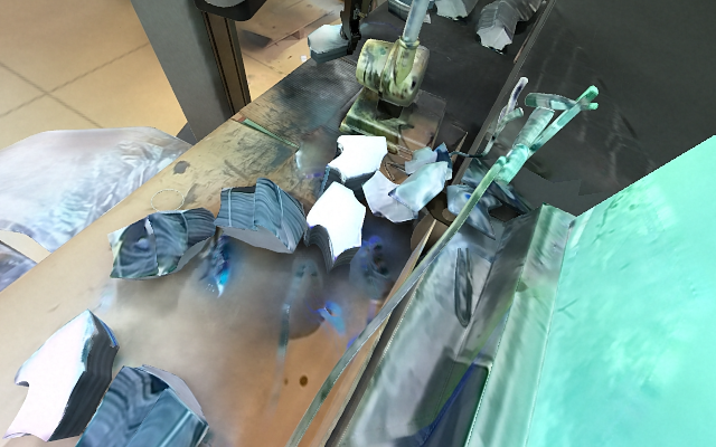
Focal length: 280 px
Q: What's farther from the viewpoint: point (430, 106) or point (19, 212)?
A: Point (430, 106) is farther.
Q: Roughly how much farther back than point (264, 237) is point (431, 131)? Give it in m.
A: About 0.224 m.
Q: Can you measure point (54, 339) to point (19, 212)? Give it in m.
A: Just about 0.334 m.
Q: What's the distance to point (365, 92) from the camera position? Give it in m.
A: Around 0.754 m.
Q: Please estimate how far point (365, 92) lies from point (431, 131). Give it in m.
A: ~0.205 m
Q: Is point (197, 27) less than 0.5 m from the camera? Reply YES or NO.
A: NO
